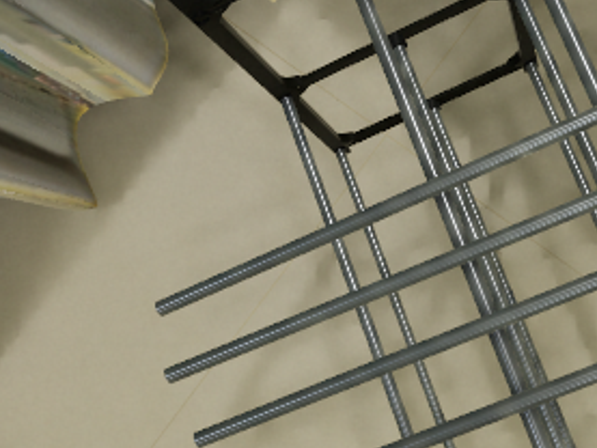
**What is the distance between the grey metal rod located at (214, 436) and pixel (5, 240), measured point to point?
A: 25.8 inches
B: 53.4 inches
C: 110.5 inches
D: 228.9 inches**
A

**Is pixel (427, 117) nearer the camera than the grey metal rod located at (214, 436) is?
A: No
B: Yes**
A

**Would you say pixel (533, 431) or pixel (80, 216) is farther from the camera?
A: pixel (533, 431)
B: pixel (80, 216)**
B

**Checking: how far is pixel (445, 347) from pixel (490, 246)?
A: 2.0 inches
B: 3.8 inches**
A

